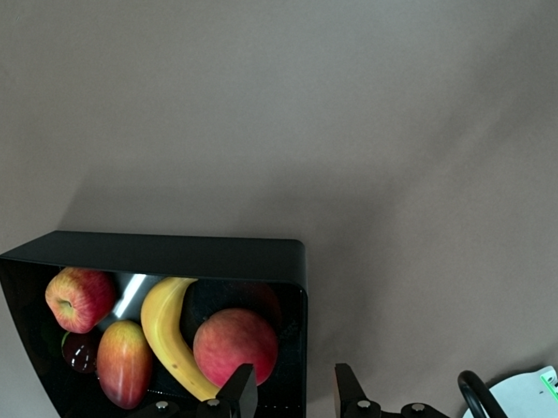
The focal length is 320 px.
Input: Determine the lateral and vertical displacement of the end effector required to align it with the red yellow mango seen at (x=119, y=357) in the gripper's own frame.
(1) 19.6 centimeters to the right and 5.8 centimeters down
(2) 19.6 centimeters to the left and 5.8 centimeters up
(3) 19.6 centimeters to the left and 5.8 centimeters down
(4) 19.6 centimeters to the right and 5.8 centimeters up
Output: 3
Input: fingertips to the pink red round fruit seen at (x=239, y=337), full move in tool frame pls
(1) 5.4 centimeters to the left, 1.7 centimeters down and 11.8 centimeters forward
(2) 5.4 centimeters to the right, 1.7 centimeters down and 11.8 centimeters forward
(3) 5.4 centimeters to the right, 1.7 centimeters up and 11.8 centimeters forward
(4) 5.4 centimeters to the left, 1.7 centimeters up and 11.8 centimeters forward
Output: 1
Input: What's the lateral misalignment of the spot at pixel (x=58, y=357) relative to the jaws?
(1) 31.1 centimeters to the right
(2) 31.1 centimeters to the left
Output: 2
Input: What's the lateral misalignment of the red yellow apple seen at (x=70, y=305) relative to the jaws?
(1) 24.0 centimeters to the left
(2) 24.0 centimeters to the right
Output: 1
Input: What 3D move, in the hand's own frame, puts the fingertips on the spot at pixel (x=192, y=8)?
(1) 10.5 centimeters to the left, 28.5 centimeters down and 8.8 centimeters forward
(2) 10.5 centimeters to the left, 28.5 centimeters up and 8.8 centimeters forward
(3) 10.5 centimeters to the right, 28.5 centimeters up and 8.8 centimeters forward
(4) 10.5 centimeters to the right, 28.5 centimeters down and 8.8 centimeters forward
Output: 2
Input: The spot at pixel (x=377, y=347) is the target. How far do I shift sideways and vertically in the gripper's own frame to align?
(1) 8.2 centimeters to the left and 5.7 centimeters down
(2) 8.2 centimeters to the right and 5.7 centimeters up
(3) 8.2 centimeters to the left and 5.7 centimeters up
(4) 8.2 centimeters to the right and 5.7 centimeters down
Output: 4
